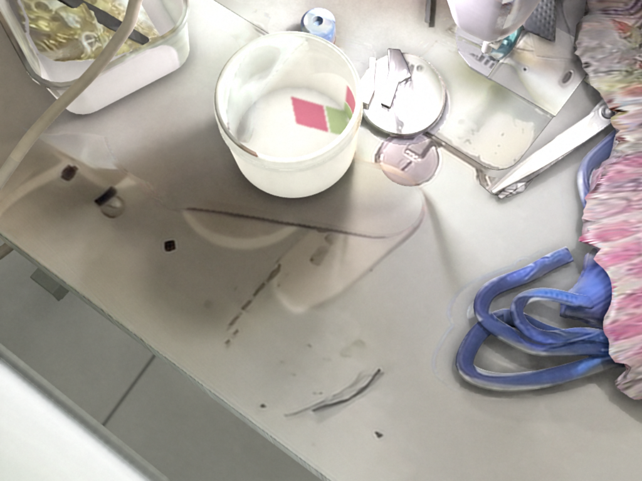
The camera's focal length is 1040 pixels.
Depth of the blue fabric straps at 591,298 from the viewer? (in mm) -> Close to 676 millimetres.
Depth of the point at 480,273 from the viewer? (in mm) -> Close to 704 millimetres.
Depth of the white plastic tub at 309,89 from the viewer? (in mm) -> Close to 753 millimetres.
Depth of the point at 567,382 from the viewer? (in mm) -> Close to 676 millimetres.
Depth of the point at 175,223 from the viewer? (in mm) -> Close to 726 millimetres.
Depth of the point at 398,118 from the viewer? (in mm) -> Close to 739 millimetres.
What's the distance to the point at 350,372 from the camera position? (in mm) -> That's 685 millimetres.
